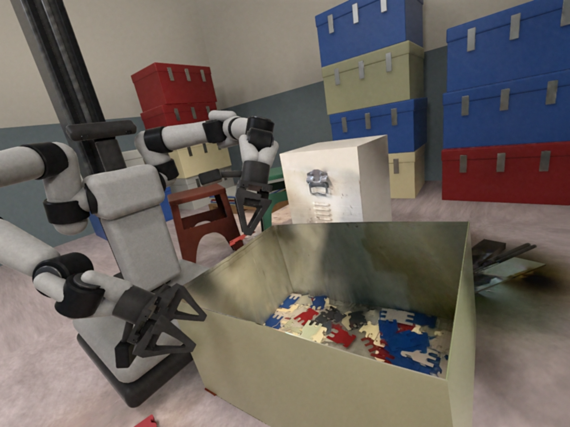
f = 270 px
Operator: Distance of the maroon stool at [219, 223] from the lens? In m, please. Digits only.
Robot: 1.415
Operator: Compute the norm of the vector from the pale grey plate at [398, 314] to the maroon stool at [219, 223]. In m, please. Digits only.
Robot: 0.940
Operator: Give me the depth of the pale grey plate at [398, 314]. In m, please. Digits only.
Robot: 0.864
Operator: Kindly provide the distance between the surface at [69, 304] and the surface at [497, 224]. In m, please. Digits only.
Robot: 1.867
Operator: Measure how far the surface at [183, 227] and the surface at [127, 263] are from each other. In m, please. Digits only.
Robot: 0.751
